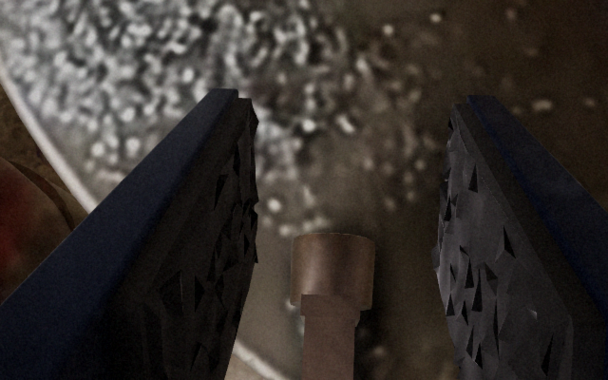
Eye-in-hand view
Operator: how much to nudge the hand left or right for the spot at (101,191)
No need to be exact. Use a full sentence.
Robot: To be in line with the spot at (101,191), the fingertips should slide 4 cm left.
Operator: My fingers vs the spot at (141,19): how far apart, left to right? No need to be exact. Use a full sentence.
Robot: With respect to the gripper tips, the lateral displacement of the spot at (141,19) is 4 cm left.
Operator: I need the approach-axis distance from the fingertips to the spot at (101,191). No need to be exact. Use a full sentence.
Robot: The axial distance from the jaws to the spot at (101,191) is 2 cm.
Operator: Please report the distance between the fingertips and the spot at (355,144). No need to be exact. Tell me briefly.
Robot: The spot at (355,144) lies roughly 3 cm from the fingertips.
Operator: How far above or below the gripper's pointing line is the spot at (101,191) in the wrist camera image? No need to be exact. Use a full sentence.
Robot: In gripper coordinates, the vertical delta from the gripper's pointing axis to the spot at (101,191) is 1 cm down.
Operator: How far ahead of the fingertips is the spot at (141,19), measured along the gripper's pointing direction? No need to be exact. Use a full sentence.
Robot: Looking down the gripper's axis, the fingertips are behind the spot at (141,19) by 4 cm.
